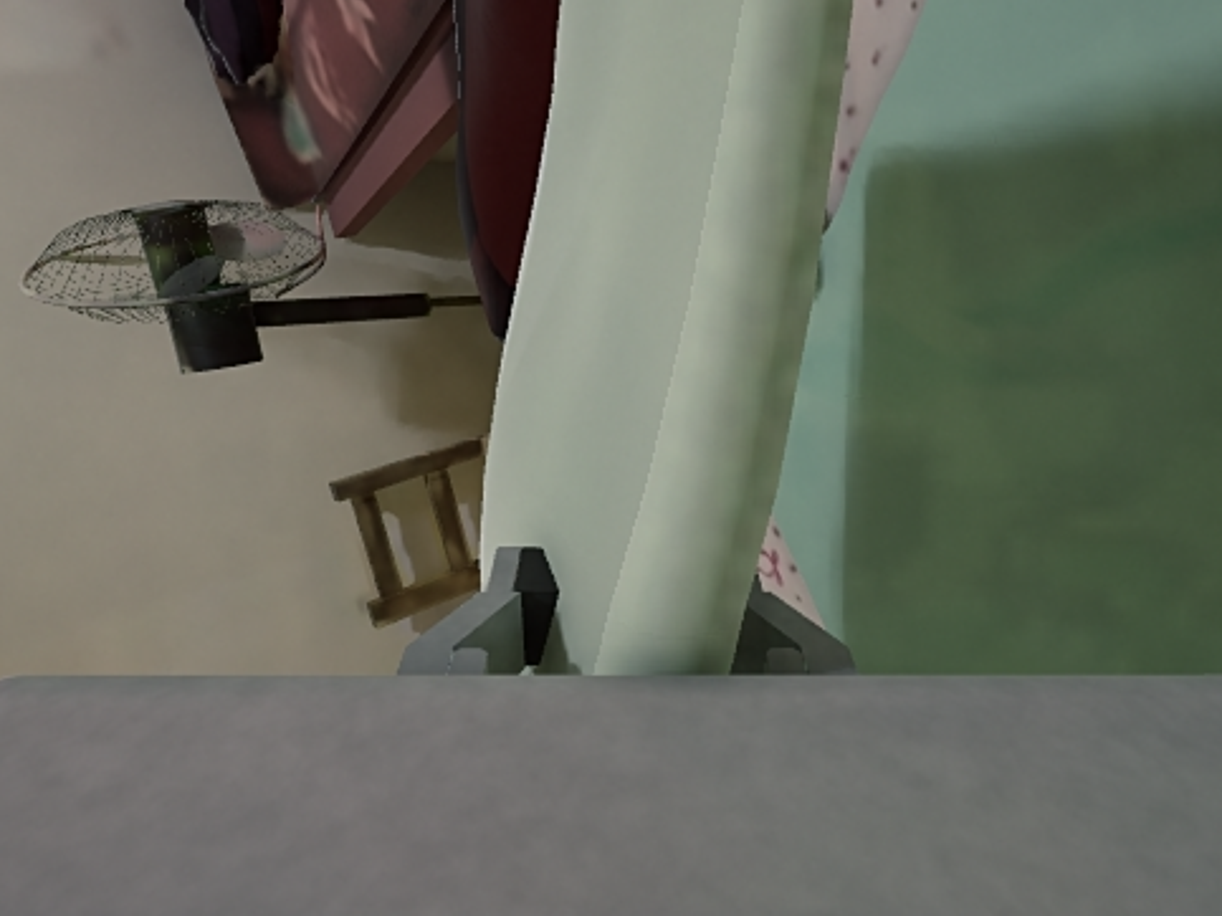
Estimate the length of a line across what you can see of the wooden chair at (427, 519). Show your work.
True size ≈ 31.2 cm
Endpoints: (409, 458), (452, 599)
Apparent size = √((452 - 409)² + (599 - 458)²) = 147 px
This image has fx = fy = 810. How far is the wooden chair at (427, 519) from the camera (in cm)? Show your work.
Depth = focal length × true size / apparent size = 810 × 31.2 / 147 = 171.9 cm
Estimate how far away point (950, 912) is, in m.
0.085
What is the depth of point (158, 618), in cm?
151.7
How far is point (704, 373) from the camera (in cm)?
10.7
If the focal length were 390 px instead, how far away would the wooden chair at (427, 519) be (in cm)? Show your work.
Depth = focal length × true size / apparent size = 390 × 31.2 / 147 = 82.8 cm
